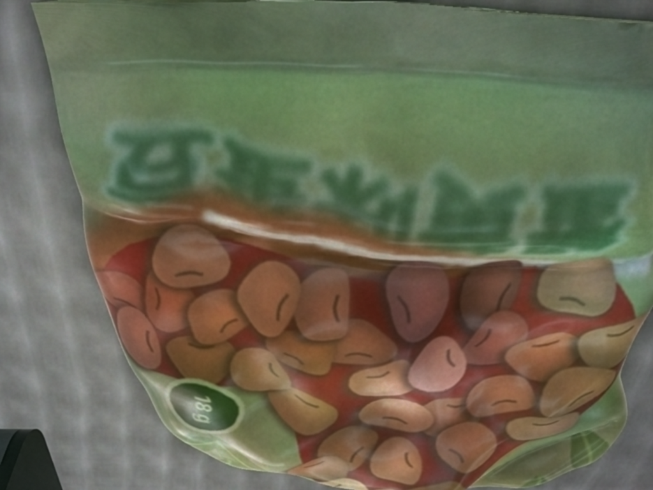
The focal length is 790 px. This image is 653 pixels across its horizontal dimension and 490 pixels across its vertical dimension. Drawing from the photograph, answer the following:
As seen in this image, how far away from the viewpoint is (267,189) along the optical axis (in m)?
0.096

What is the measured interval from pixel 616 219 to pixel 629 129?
0.039 ft

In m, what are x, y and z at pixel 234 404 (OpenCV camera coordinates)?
(-0.013, 0.023, 0.115)

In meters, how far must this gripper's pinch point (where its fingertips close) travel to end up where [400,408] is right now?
0.013

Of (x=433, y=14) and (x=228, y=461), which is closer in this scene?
(x=433, y=14)

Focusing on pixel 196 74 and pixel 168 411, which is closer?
pixel 196 74

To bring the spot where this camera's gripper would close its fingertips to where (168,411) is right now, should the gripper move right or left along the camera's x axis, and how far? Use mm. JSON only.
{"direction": "left", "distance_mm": 33}

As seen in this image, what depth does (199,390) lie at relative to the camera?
0.372 feet

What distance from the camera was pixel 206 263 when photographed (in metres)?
0.103

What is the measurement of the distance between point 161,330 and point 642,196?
0.067m

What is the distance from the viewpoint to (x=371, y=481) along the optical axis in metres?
0.123

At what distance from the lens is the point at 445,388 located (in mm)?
112

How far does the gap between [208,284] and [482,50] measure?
4.6 cm

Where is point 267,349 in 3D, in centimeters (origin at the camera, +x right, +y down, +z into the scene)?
(-0.8, 1.4, 10.7)

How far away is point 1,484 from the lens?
0.083 m

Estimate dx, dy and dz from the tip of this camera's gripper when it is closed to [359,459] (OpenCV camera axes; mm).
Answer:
(-4, 8, 18)

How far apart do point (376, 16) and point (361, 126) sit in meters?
0.013

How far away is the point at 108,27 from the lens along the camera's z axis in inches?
3.78

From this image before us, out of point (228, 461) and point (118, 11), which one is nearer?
point (118, 11)

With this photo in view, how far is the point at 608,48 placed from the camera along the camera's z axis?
0.098 meters

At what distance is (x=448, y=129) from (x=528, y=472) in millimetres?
61

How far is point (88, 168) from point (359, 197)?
0.111 ft

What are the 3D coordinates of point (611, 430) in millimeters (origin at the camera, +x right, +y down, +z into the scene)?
(45, 29, 124)

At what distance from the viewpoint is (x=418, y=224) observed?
96 mm
